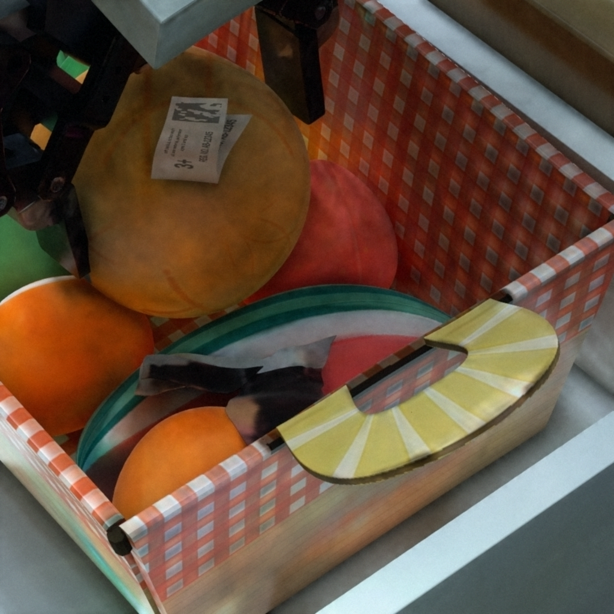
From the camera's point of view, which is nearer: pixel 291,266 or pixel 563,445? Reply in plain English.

Pixel 563,445, it seems.

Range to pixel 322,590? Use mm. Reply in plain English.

That's 697 mm.

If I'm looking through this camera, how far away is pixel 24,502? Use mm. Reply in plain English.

730 mm from the camera.

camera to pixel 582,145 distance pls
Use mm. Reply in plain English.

685 mm, roughly.

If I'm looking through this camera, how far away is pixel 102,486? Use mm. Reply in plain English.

It's 692 mm away.

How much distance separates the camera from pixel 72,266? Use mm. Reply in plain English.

Somewhere near 690 mm.

